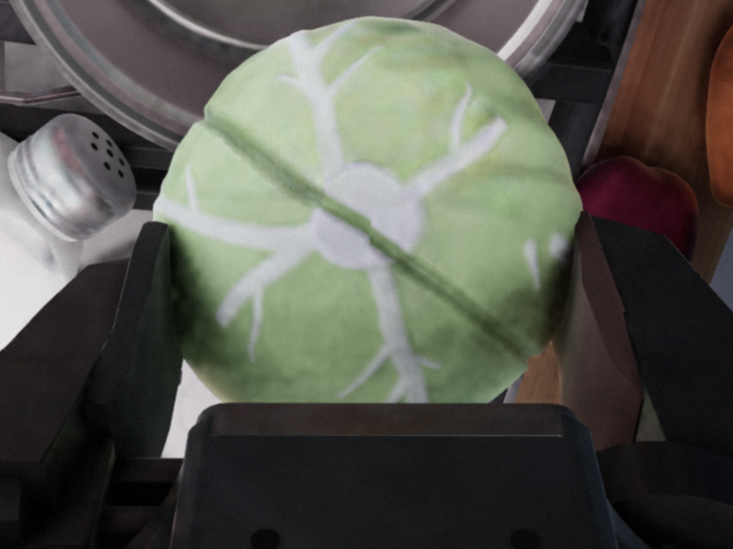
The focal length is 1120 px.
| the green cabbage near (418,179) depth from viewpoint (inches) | 5.0 |
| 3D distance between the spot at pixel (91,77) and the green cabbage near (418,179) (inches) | 3.0 |
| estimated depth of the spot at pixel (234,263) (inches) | 5.2 |
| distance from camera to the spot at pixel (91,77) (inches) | 7.1 |
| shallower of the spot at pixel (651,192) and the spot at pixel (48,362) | spot at pixel (48,362) |
